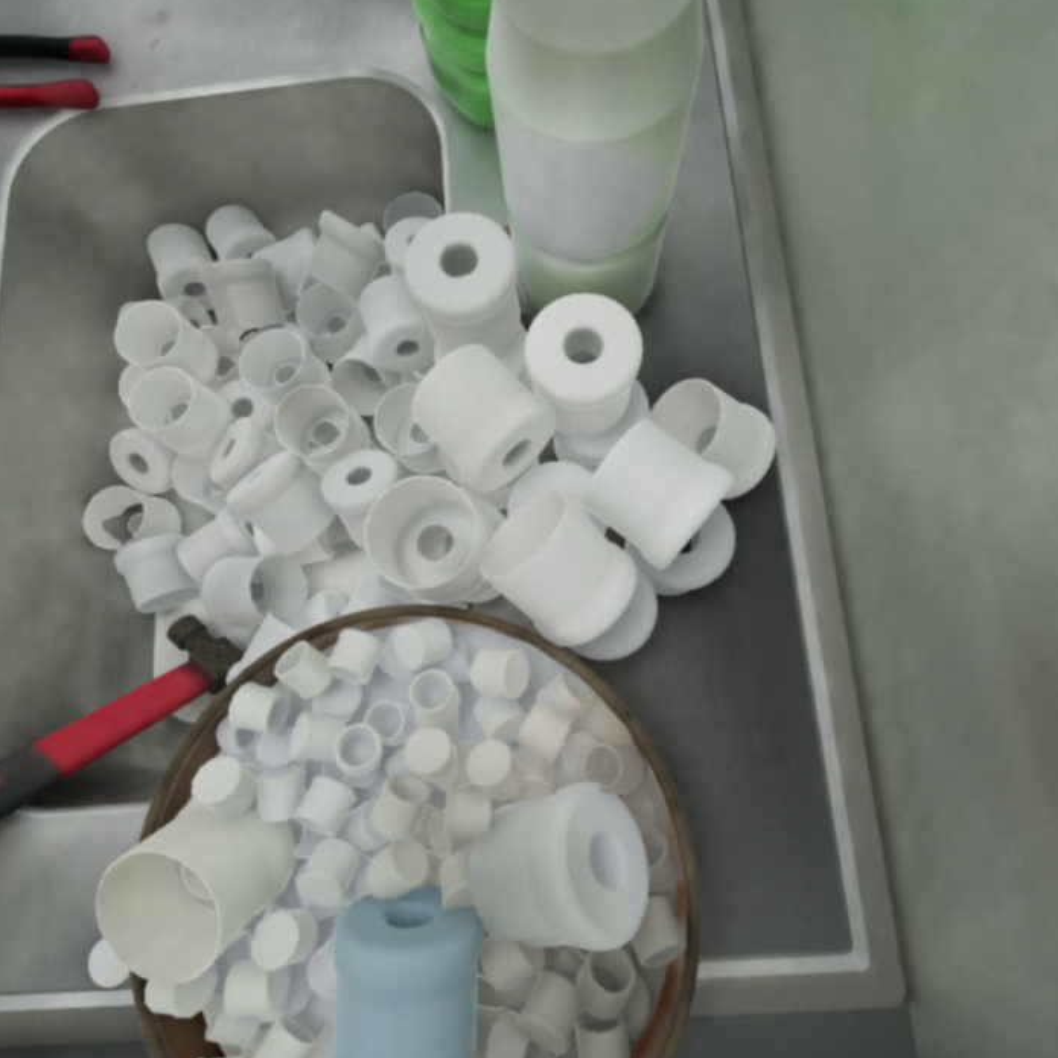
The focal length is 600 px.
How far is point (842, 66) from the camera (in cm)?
31.3
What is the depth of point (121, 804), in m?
0.373
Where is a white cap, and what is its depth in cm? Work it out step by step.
Pixel: (585, 585)
Edges: (521, 610), (599, 530)
Size in pixels = √((599 − 521)² + (610 − 530)²) = 112 px
True size ≈ 5.1 cm
Distance = focal length × true size ÷ size in pixels = 600 × 5.1 ÷ 112 = 27.3 cm
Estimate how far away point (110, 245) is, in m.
0.552
